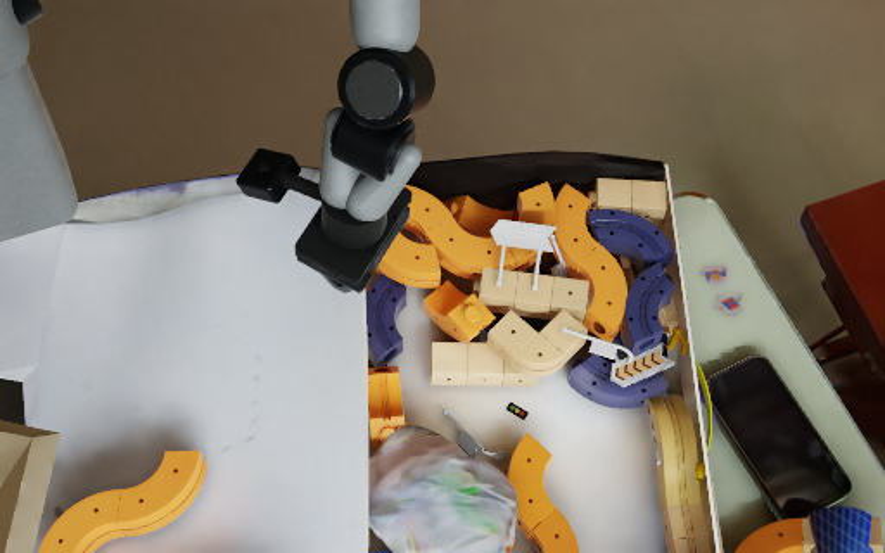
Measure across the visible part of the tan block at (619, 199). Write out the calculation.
Actual size ≈ 8.1 cm
Edge pixels: (587, 197), (667, 203)
Size in the image = √((667 − 587)² + (203 − 197)²) = 80 px
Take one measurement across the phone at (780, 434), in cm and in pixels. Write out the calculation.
Actual size ≈ 8.2 cm
Edge pixels: (740, 461), (807, 418)
Size in the image = √((807 − 740)² + (461 − 418)²) = 80 px
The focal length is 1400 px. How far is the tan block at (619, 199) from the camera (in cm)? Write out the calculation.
Depth = focal length × actual size ÷ size in the image = 1400 × 8.1 ÷ 80 = 141.8 cm
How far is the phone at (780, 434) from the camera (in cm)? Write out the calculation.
Depth = focal length × actual size ÷ size in the image = 1400 × 8.2 ÷ 80 = 143.5 cm
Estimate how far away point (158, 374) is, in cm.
137.1
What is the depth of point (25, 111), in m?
1.193
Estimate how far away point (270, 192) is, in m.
1.213
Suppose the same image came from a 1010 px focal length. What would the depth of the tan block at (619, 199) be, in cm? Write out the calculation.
Depth = focal length × actual size ÷ size in the image = 1010 × 8.1 ÷ 80 = 102.3 cm
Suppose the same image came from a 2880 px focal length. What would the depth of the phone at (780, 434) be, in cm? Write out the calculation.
Depth = focal length × actual size ÷ size in the image = 2880 × 8.2 ÷ 80 = 295.2 cm
